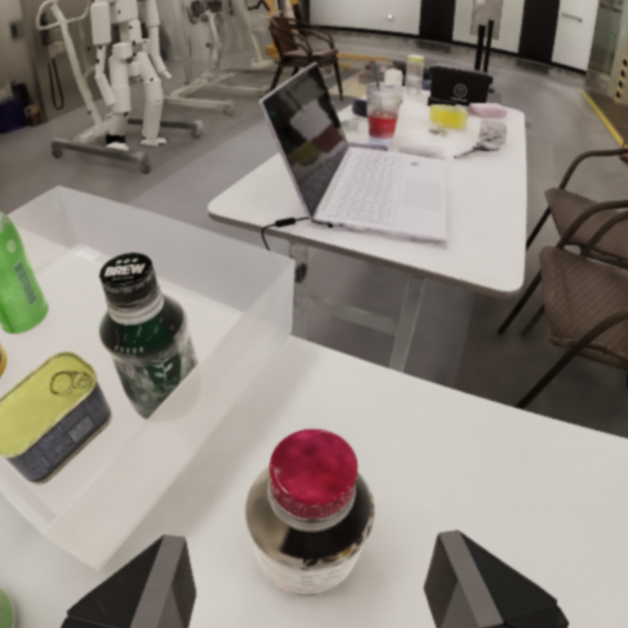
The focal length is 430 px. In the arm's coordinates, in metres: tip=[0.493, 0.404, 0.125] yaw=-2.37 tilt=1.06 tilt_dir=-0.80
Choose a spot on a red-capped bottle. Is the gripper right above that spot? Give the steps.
Red-capped bottle: at (299, 556)
Spot straight below the gripper: (302, 612)
Gap right in the image ≈ -0.003 m
Gap up in the image ≈ 0.016 m
Image right, in the arm's axes = (cos(yaw), sin(yaw)) = (cos(-2.37), sin(-2.37)) = (-0.717, -0.697)
Image up, in the arm's axes = (-sin(yaw), cos(yaw)) = (0.697, -0.717)
Move = gap right * image right + gap up * image up = -0.003 * (-0.717, -0.697) + 0.016 * (0.697, -0.717) = (0.013, -0.009) m
Target = tip + move = (0.493, 0.404) + (0.013, -0.009) = (0.506, 0.395) m
Distance to move = sqrt(0.013^2 + (-0.009)^2) = 0.016 m
Lined up (within 0.02 m)? 0.016 < 0.02, so yes
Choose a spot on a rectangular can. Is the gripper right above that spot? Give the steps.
Rectangular can: at (39, 435)
Spot straight below the gripper: (302, 612)
Gap right in the image ≈ -0.179 m
Gap up in the image ≈ 0.089 m
Image right, in the arm's axes = (cos(yaw), sin(yaw)) = (cos(-2.37), sin(-2.37)) = (-0.717, -0.697)
Image up, in the arm's axes = (-sin(yaw), cos(yaw)) = (0.697, -0.717)
Move = gap right * image right + gap up * image up = -0.179 * (-0.717, -0.697) + 0.089 * (0.697, -0.717) = (0.190, 0.061) m
Target = tip + move = (0.493, 0.404) + (0.190, 0.061) = (0.683, 0.465) m
Distance to move = sqrt(0.190^2 + 0.061^2) = 0.200 m
Lined up (within 0.02 m)? 0.200 >= 0.02, so no
